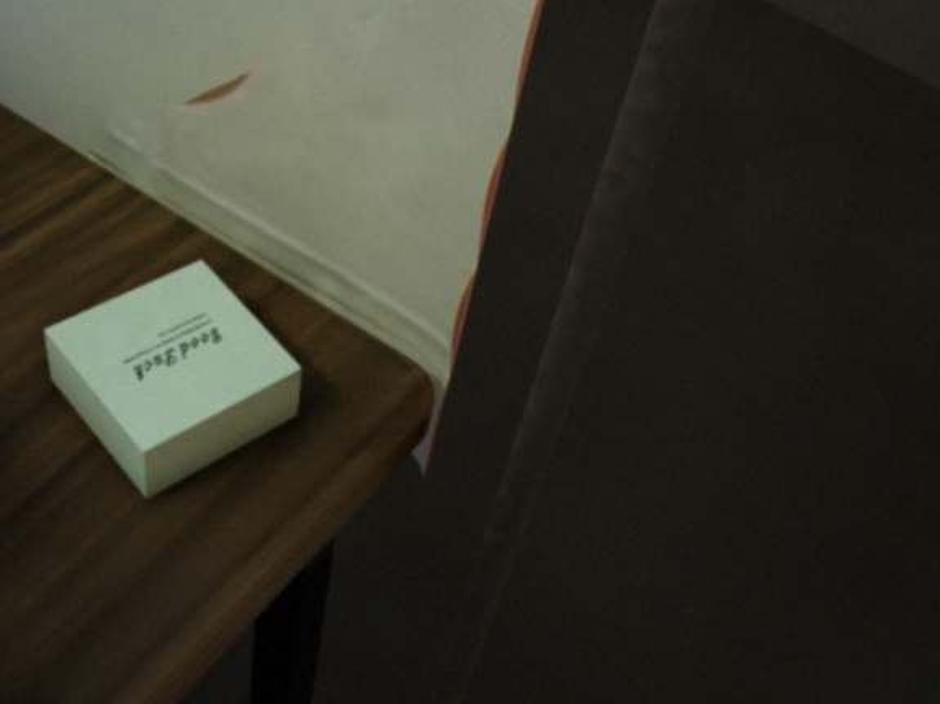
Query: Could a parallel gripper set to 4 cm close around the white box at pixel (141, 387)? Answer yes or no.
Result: no
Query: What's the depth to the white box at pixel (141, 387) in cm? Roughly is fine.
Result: 51
